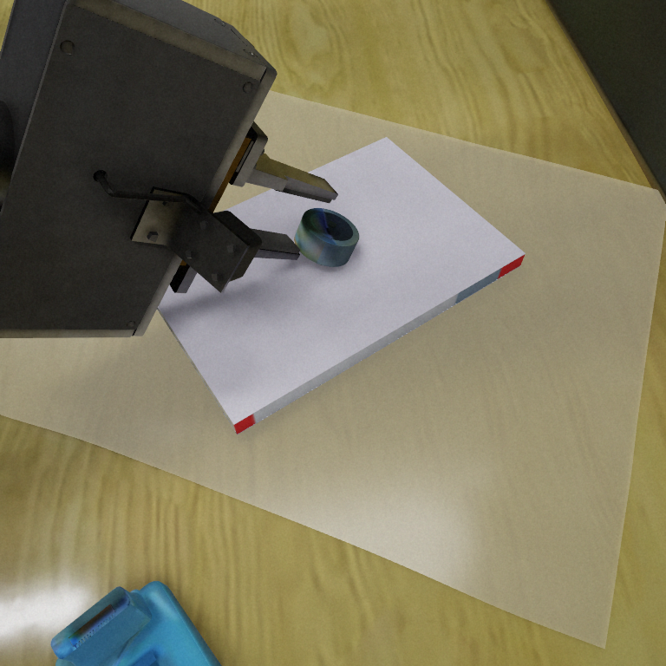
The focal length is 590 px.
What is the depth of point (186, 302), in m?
0.354
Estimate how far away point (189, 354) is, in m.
0.332
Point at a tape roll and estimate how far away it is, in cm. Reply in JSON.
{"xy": [334, 243], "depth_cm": 34.5}
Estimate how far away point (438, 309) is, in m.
0.355
